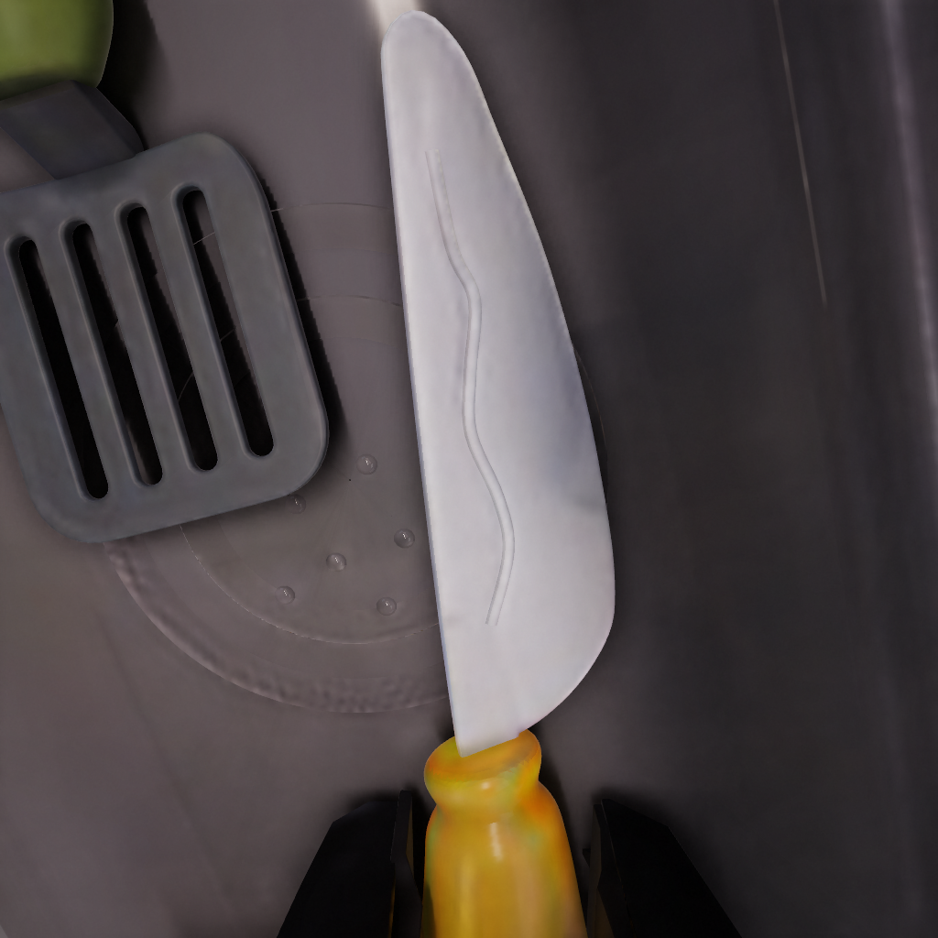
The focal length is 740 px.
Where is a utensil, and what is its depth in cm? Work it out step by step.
Pixel: (553, 548)
Edges: (421, 477), (599, 469)
Span in pixels = √((599 − 421)² + (477 − 469)²) = 178 px
Physical span ≈ 2.0 cm
Depth = focal length × physical span / span in pixels = 740 × 2.0 / 178 = 8.3 cm
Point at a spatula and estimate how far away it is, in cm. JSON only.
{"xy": [90, 169], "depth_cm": 7.4}
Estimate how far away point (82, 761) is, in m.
0.097
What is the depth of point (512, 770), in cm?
7.8
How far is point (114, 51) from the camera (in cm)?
7.5
